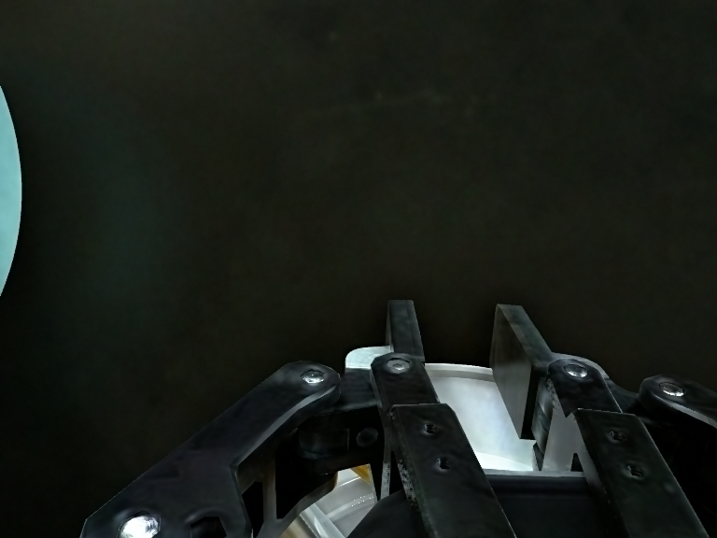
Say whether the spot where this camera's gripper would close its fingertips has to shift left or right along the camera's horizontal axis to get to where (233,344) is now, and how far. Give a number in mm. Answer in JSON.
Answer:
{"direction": "left", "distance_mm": 66}

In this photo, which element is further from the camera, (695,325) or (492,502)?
(695,325)

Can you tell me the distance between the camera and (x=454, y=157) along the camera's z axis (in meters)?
0.180

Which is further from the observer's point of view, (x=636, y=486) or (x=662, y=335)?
(x=662, y=335)

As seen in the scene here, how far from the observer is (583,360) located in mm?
142

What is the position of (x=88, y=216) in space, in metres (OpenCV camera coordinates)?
(-0.084, -0.016, 0.178)

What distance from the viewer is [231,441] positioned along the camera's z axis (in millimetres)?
98

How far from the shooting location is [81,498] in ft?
0.559

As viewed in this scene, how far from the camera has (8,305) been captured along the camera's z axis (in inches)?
6.90

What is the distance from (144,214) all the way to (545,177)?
12.7 centimetres

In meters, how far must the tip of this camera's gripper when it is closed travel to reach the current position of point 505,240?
0.034

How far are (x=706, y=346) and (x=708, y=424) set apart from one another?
0.251 feet

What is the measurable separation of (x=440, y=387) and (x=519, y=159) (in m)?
0.076

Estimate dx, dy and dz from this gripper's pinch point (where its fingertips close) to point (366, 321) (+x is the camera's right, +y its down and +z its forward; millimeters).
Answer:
(-25, -3, 4)

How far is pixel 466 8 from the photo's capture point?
0.185 m

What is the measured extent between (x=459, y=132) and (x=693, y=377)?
0.105 m

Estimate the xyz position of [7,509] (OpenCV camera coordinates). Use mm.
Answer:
(-105, 72, 170)

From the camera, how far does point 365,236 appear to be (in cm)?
17.8

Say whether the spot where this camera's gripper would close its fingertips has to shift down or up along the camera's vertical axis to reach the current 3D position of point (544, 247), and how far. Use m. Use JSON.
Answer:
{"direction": "up", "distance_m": 0.026}

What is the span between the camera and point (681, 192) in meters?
0.180

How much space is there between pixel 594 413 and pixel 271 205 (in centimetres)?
11.3

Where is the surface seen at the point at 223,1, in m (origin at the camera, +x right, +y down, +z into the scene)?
(-0.044, -0.087, 0.184)

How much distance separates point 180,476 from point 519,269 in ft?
0.400

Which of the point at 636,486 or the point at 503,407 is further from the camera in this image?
the point at 503,407

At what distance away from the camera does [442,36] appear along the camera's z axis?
184 mm
